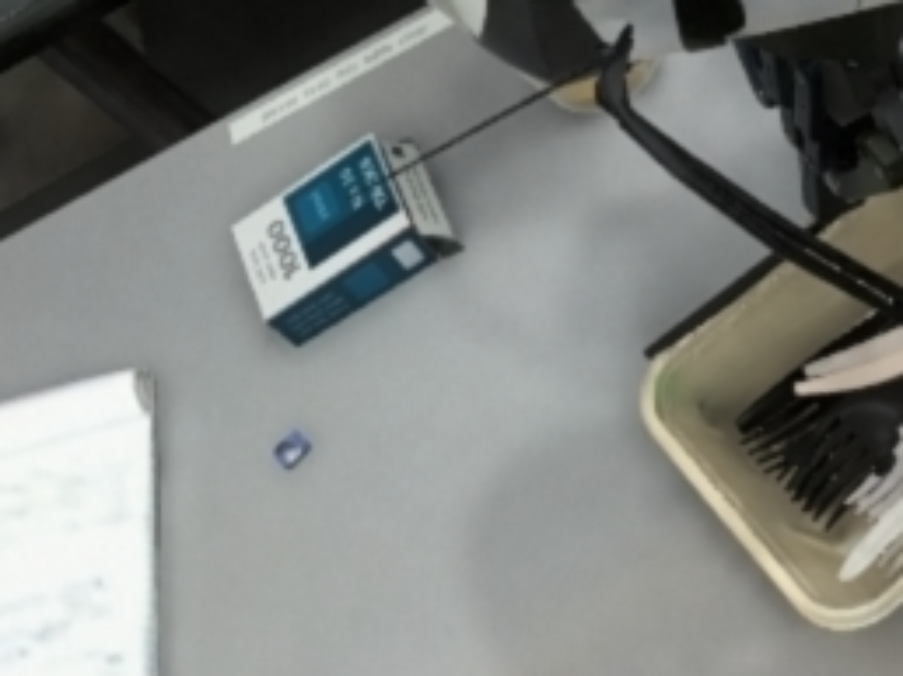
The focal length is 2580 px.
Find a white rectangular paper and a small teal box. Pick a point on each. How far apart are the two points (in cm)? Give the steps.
White rectangular paper: pixel (50, 611), depth ≈ 125.4 cm
Small teal box: pixel (295, 236), depth ≈ 124.7 cm
Offset in the image plane ≈ 21.8 cm
Depth offset = 125.4 - 124.7 = 0.7 cm
Distance = √(offset in the image plane² + depth offset²) = √(21.8² + 0.7²) = 21.8 cm
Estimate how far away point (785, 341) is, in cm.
106.5
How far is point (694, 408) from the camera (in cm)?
106.5
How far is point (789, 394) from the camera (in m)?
1.064
